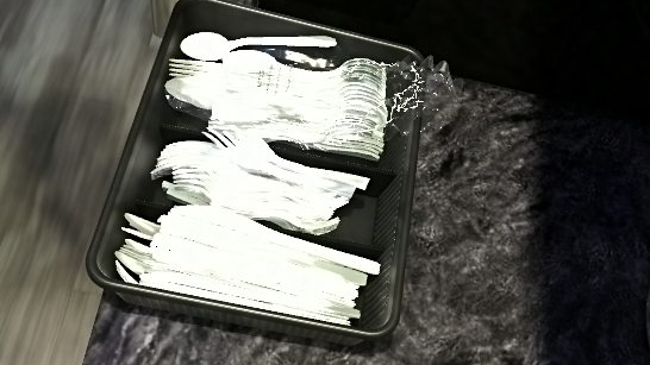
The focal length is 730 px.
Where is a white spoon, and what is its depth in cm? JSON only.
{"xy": [210, 48], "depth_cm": 68.2}
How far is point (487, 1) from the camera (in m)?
0.698
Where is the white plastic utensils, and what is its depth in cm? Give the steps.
Pixel: (320, 95)
Endpoints: (202, 73), (456, 114)
Apparent span = sqrt((456 - 202)^2 + (114 - 73)^2) = 257 px
Actual span: about 23.5 cm
Distance from the camera = focal length * actual span / apparent span = 730 * 23.5 / 257 = 66.8 cm
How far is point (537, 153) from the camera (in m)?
0.778
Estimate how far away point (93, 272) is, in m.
0.536
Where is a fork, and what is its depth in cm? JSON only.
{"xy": [255, 161], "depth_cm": 63.0}
